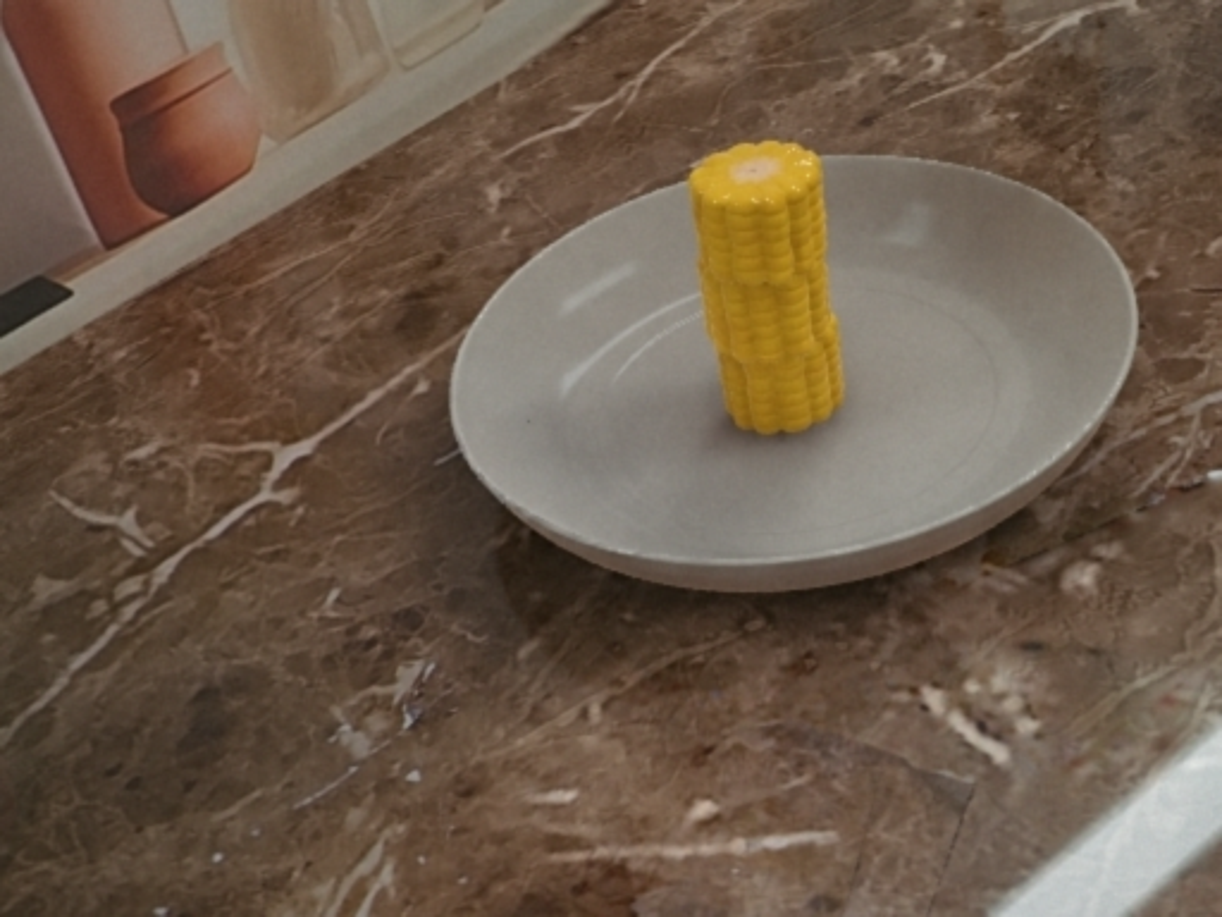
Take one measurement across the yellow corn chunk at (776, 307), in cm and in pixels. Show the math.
True size: about 4.5 cm
Opposite edges: (704, 309), (830, 307)
Apparent size = sqrt((830 - 704)^2 + (309 - 307)^2) = 126 px
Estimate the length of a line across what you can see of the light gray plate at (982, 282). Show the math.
True size: about 24.6 cm
Opposite edges: (456, 439), (1138, 312)
Apparent size = sqrt((1138 - 456)^2 + (439 - 312)^2) = 694 px
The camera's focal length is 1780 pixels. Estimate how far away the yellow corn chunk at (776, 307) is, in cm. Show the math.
Depth = focal length * true size / apparent size = 1780 * 4.5 / 126 = 63.6 cm
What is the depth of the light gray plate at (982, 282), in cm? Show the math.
Depth = focal length * true size / apparent size = 1780 * 24.6 / 694 = 63.1 cm
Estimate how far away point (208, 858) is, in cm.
55.3
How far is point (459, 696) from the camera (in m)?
0.588
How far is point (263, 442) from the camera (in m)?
0.724
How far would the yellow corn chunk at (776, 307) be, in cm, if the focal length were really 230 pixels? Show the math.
Depth = focal length * true size / apparent size = 230 * 4.5 / 126 = 8.2 cm
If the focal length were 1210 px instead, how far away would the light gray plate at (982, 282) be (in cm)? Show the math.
Depth = focal length * true size / apparent size = 1210 * 24.6 / 694 = 42.9 cm
